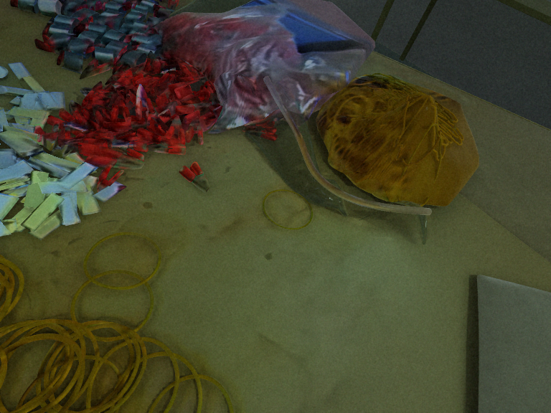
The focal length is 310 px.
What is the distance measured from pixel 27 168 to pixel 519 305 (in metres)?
0.399

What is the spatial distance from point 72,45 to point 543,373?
1.717ft

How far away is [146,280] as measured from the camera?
20.2 cm

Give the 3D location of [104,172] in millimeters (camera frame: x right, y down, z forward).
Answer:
(-138, -28, 248)

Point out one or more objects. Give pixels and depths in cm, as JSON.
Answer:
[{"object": "yellow rubber band", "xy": [135, 285], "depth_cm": 19.8}, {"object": "red-handled clip", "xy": [199, 182], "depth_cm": 26.7}]

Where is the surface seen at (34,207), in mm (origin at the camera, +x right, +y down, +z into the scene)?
(-171, 1, 217)

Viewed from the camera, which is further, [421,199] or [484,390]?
[421,199]

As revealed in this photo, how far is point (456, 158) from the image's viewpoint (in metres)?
0.328

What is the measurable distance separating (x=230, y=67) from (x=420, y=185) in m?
0.231

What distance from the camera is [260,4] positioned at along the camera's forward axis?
1.766ft

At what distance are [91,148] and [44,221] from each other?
0.072 meters

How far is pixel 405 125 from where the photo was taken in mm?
278

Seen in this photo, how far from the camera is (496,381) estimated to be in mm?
207

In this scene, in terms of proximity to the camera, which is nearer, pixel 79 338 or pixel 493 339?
pixel 79 338

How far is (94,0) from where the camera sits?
426 mm

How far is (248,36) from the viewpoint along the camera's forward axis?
369mm

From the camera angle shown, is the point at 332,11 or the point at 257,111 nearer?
the point at 257,111

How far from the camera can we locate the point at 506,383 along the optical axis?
8.11 inches
